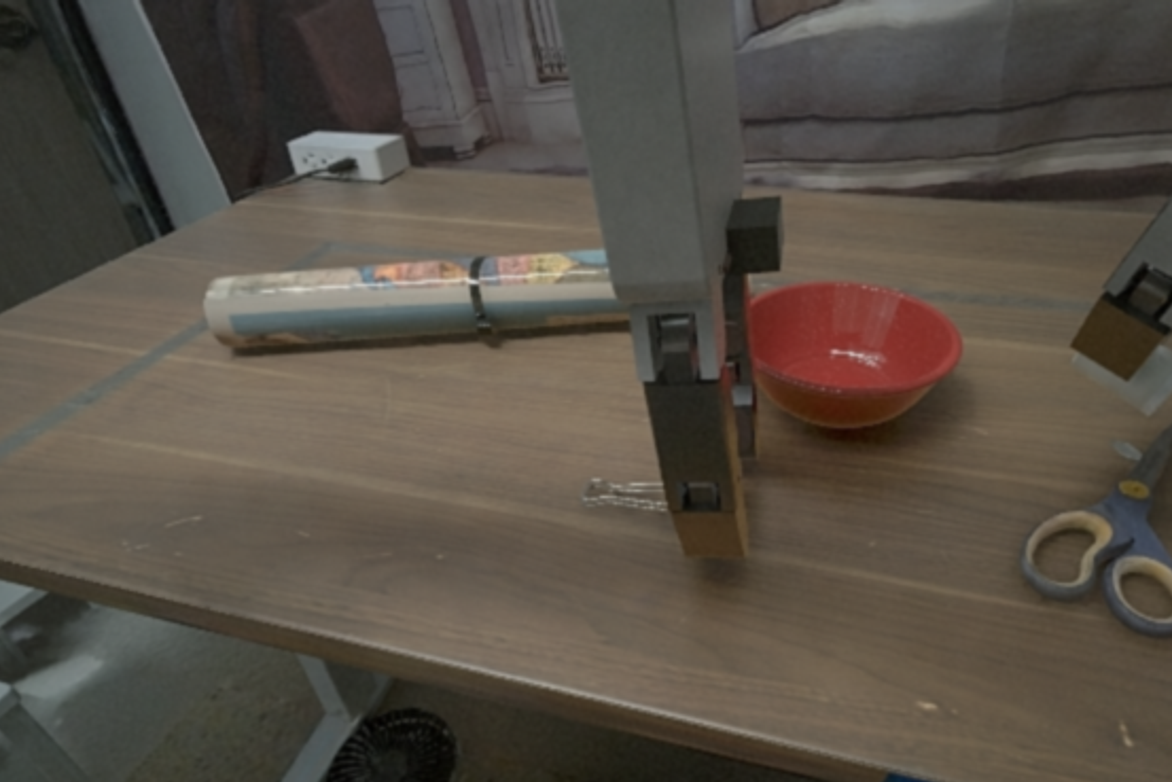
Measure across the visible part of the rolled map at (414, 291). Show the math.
Real size ≈ 6.0 cm
Edges: (412, 263), (418, 334)
Apparent size = sqrt((418 - 412)^2 + (334 - 263)^2) = 71 px
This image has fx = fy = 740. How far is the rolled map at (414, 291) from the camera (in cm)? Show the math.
Depth = focal length * real size / apparent size = 740 * 6.0 / 71 = 62.5 cm
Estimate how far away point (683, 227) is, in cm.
27.3
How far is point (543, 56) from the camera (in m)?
0.914
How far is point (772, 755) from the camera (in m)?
0.341
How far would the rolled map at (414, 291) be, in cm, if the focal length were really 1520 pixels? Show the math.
Depth = focal length * real size / apparent size = 1520 * 6.0 / 71 = 128.5 cm
